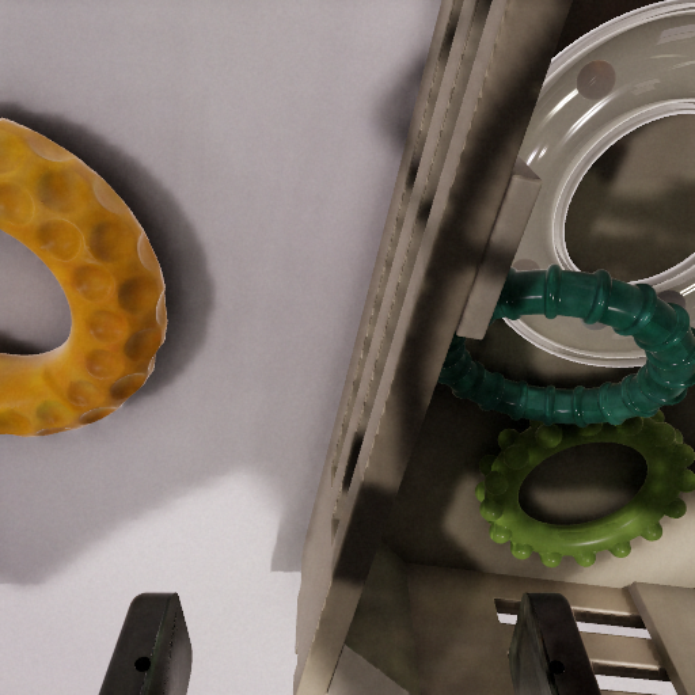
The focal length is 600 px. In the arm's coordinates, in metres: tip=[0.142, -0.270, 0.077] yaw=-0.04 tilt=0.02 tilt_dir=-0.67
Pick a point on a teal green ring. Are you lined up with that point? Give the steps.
Teal green ring: at (631, 315)
Spot straight below the gripper: (343, 355)
Error right in the image: about 0.058 m
Error up in the image: about 0.037 m
Image right, in the arm's axes = (cos(yaw), sin(yaw)) = (cos(-0.04), sin(-0.04)) = (0.999, -0.040)
Image up, in the arm's axes = (-sin(yaw), cos(yaw)) = (0.040, 0.999)
Move = error right * image right + error up * image up = 0.058 * (0.999, -0.040) + 0.037 * (0.040, 0.999) = (0.059, 0.035) m
Goal = tip + move = (0.142, -0.270) + (0.059, 0.035) = (0.201, -0.235) m
Distance to move = sqrt(0.059^2 + 0.035^2) = 0.069 m
Lined up (within 0.02 m)? 0.069 >= 0.02, so no
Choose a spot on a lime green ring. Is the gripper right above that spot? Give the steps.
Lime green ring: at (661, 448)
Spot straight below the gripper: (343, 355)
Error right in the image: about 0.094 m
Error up in the image: about -0.024 m
Image right, in the arm's axes = (cos(yaw), sin(yaw)) = (cos(-0.04), sin(-0.04)) = (0.999, -0.040)
Image up, in the arm's axes = (-sin(yaw), cos(yaw)) = (0.040, 0.999)
Move = error right * image right + error up * image up = 0.094 * (0.999, -0.040) + (-0.024) * (0.040, 0.999) = (0.093, -0.028) m
Goal = tip + move = (0.142, -0.270) + (0.093, -0.028) = (0.235, -0.298) m
Distance to move = sqrt(0.093^2 + (-0.028)^2) = 0.097 m
Lined up (within 0.02 m)? 0.097 >= 0.02, so no
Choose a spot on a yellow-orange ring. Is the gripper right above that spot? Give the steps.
Yellow-orange ring: at (98, 234)
Spot straight below the gripper: (343, 355)
Error right in the image: about -0.055 m
Error up in the image: about 0.046 m
Image right, in the arm's axes = (cos(yaw), sin(yaw)) = (cos(-0.04), sin(-0.04)) = (0.999, -0.040)
Image up, in the arm's axes = (-sin(yaw), cos(yaw)) = (0.040, 0.999)
Move = error right * image right + error up * image up = -0.055 * (0.999, -0.040) + 0.046 * (0.040, 0.999) = (-0.053, 0.048) m
Goal = tip + move = (0.142, -0.270) + (-0.053, 0.048) = (0.089, -0.222) m
Distance to move = sqrt((-0.053)^2 + 0.048^2) = 0.072 m
Lined up (within 0.02 m)? 0.072 >= 0.02, so no
